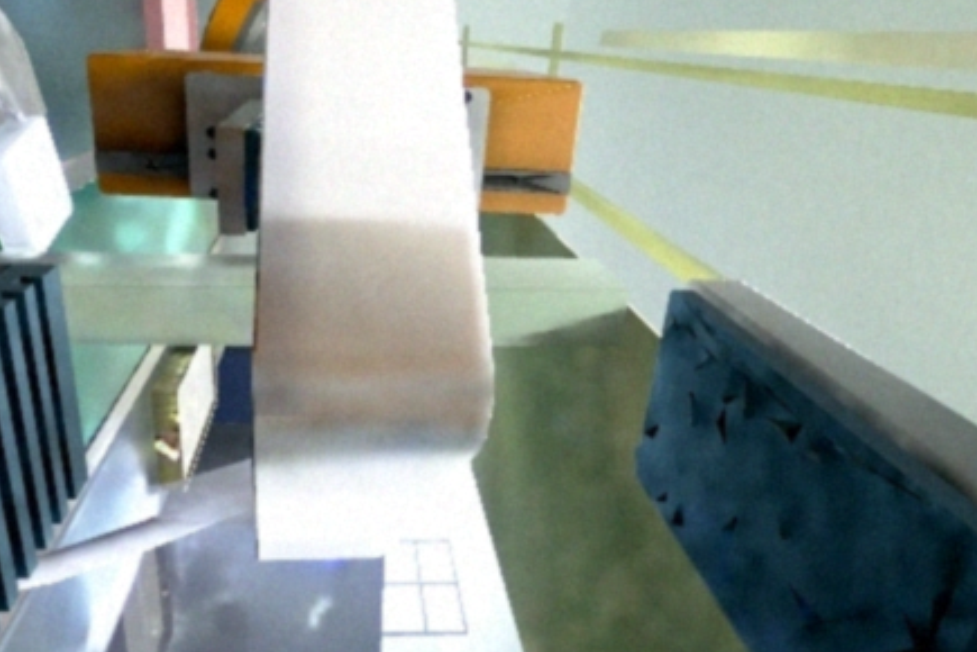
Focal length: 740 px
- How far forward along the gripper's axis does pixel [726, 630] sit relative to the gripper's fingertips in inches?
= 9.3
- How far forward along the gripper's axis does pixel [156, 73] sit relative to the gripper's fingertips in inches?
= 7.1
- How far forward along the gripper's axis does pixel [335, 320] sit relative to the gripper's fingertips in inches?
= 0.3
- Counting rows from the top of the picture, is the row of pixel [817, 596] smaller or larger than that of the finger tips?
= larger
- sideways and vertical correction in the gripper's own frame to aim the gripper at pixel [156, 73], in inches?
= 2.4 to the left, 0.9 up
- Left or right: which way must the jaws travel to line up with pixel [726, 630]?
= right
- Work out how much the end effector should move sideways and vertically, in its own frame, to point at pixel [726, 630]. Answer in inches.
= 7.9 to the right, 10.8 down
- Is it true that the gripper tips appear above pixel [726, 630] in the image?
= yes
